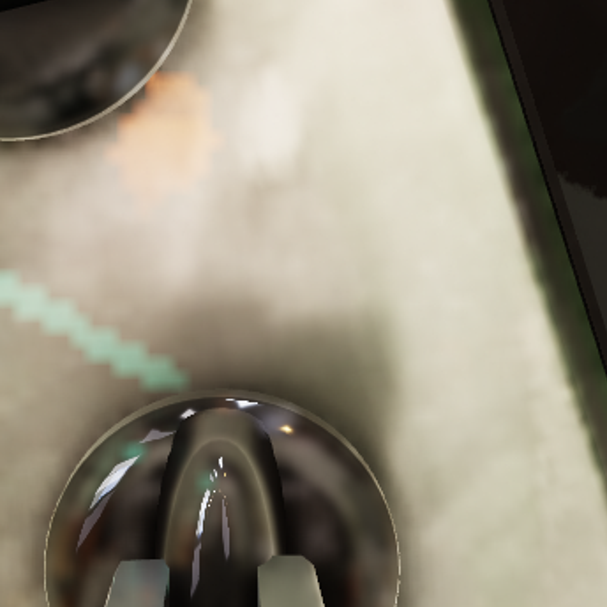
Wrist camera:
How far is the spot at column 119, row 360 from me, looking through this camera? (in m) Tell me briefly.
Roughly 0.151 metres from the viewpoint.

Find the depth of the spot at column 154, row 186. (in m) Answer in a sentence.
The depth is 0.149 metres.

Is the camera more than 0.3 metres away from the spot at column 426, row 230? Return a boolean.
False

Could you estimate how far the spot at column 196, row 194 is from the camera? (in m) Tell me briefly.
About 0.149 metres.

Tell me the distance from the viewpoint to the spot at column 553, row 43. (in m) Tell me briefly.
Close to 0.163 metres.

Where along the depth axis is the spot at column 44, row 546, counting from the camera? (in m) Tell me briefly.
Maybe 0.154 metres.

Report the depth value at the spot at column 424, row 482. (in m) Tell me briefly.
0.156 metres.

